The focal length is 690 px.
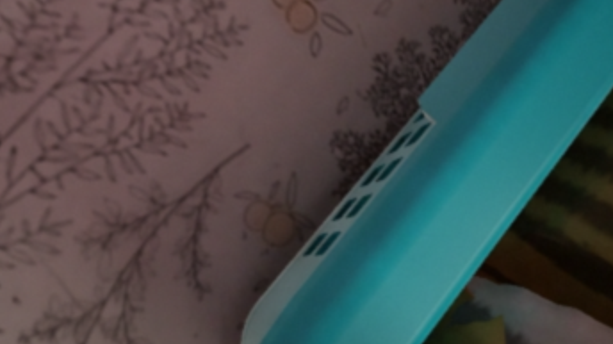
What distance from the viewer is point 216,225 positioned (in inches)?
7.29

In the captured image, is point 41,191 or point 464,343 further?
point 41,191

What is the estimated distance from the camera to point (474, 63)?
104mm

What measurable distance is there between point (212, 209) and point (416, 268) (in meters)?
0.10

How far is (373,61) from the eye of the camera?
20.7 centimetres

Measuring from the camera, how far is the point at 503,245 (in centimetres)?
13.6

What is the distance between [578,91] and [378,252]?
0.126 feet

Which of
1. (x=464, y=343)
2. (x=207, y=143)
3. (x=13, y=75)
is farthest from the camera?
(x=207, y=143)

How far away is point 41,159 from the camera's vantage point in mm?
164

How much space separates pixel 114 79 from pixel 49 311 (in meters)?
0.06

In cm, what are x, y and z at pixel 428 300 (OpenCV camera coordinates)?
(1.5, 1.6, 8.9)

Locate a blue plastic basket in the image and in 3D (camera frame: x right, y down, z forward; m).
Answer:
[531, 41], at (0.031, -0.018, 0.099)

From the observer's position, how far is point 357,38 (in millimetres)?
205

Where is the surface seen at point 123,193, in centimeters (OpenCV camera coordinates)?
(-4.7, 0.5, 17.4)

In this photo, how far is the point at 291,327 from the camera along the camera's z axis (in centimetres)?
8.4

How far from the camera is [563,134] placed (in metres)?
0.10

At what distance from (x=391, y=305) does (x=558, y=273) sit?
5.6 centimetres

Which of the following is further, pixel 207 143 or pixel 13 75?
pixel 207 143
